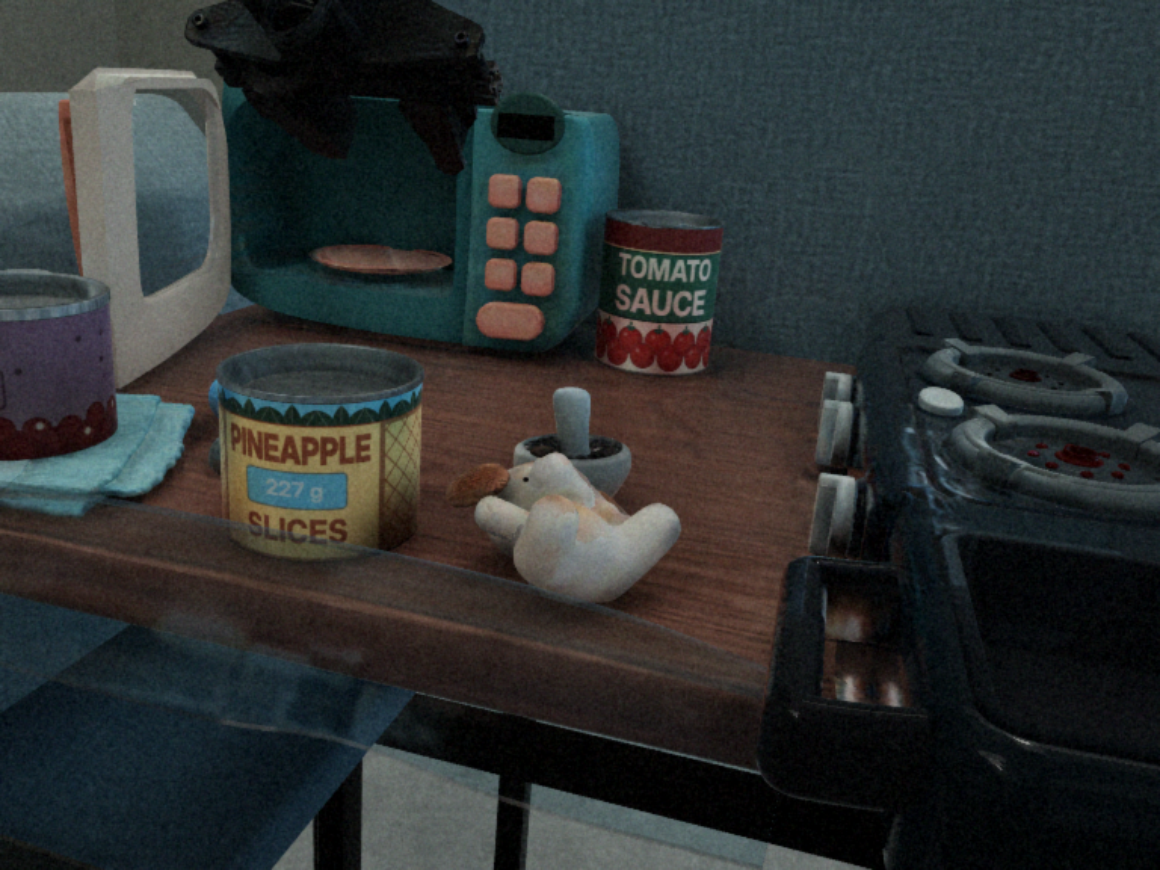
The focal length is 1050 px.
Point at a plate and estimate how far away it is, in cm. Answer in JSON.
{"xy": [396, 260], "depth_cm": 64.7}
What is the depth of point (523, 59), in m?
0.649
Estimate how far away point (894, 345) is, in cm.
50.2
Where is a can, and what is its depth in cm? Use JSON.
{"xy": [651, 262], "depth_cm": 55.6}
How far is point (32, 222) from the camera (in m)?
0.614
